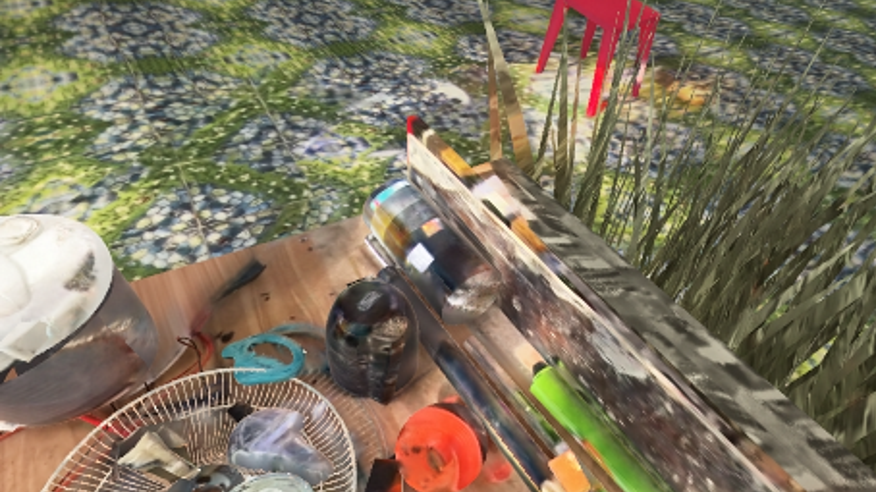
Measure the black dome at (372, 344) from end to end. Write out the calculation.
Real span: about 17.7 cm
Opposite edges: (372, 274), (372, 398)
Span in the image = 398 - 274 = 124 px
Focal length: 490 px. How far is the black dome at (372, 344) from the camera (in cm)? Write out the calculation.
Depth = focal length * real span / span in the image = 490 * 17.7 / 124 = 69.9 cm
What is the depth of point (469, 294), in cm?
75.2
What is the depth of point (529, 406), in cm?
69.4
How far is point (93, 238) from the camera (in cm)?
60.0
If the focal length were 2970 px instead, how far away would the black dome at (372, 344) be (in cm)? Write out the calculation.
Depth = focal length * real span / span in the image = 2970 * 17.7 / 124 = 423.9 cm
